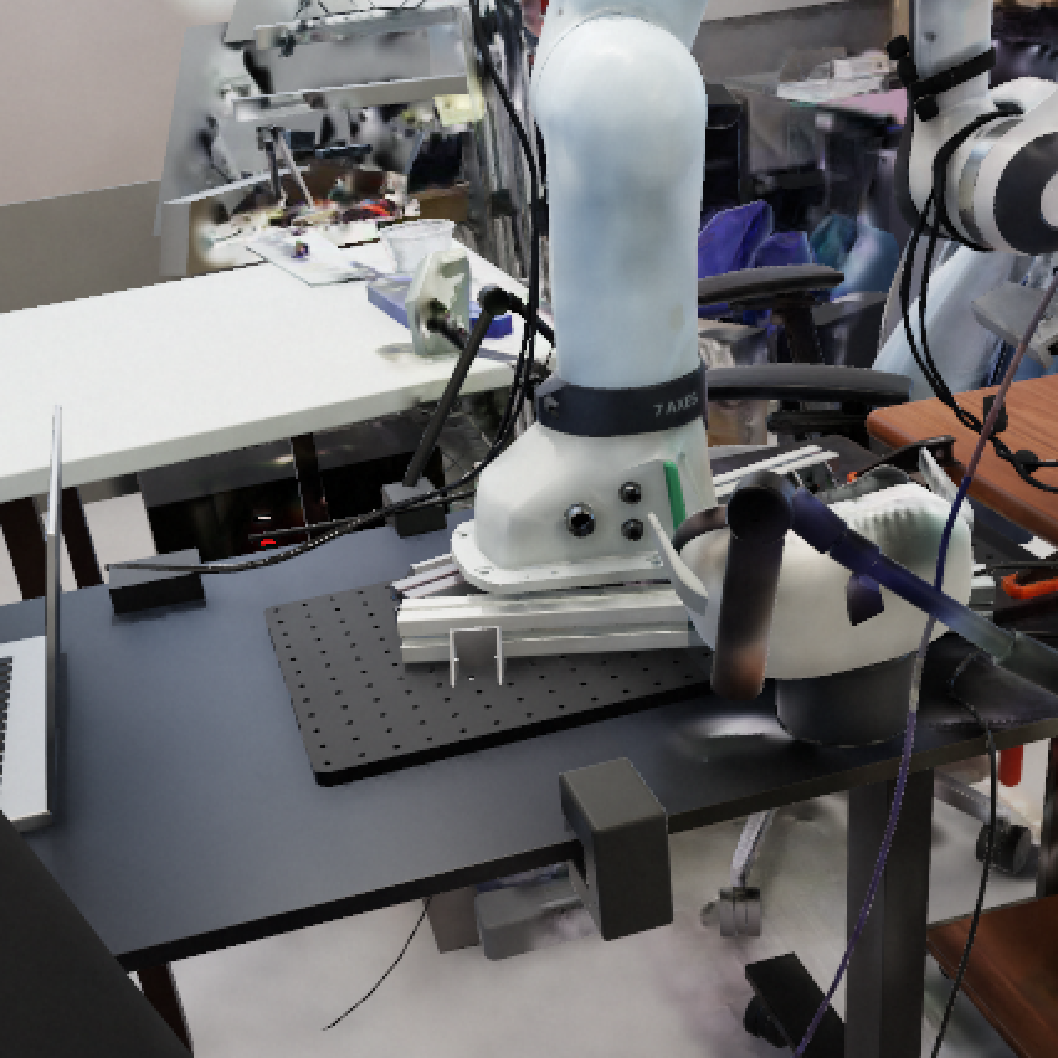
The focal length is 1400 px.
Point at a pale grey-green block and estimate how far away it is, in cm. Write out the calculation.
Position in the image: (425, 309)
Edge pixels: (438, 250), (438, 354)
Size in the image = 354 − 250 = 104 px
Real size ≈ 11.7 cm
Distance from the camera = focal length × real size ÷ size in the image = 1400 × 11.7 ÷ 104 = 157.5 cm
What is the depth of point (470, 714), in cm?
105.1
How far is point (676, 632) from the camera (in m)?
1.09
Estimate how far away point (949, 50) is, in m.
1.07
